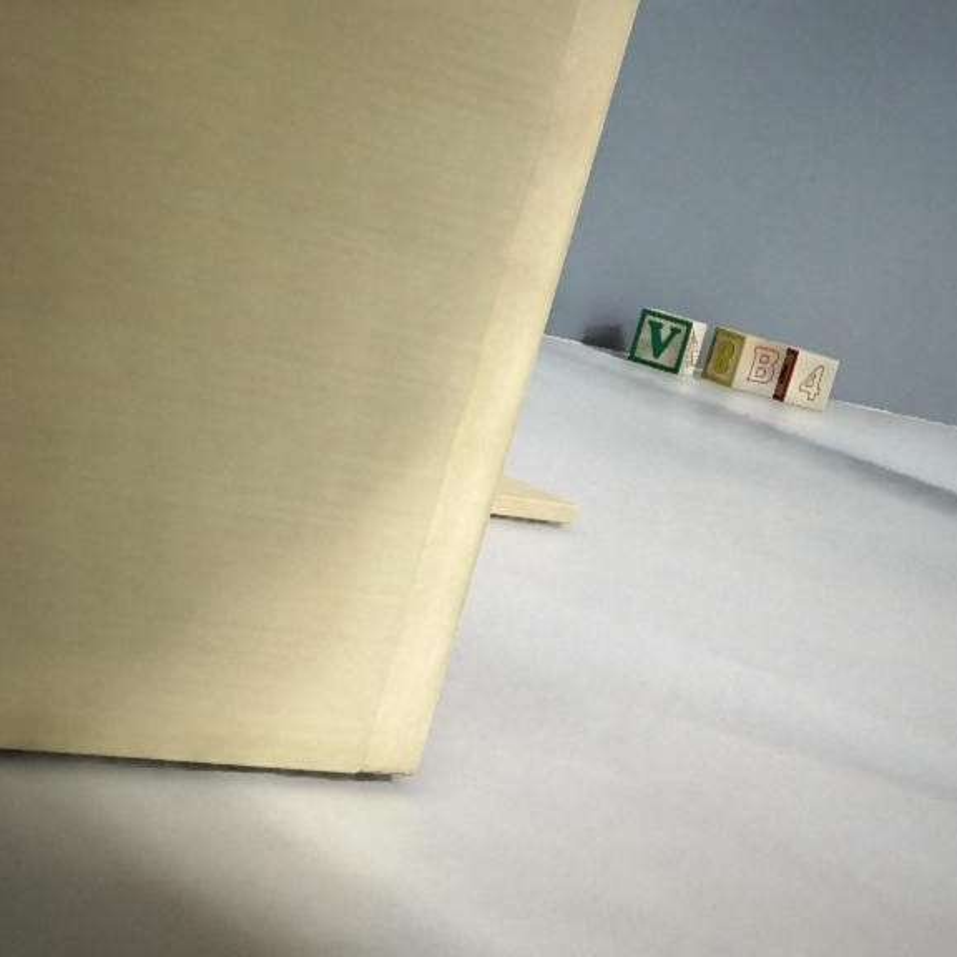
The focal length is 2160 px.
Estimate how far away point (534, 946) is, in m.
0.23
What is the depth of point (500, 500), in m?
0.50
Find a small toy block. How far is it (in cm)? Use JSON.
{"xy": [672, 333], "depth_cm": 117.2}
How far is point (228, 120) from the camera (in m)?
0.23
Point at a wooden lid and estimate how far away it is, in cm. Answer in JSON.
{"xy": [512, 500], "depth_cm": 50.5}
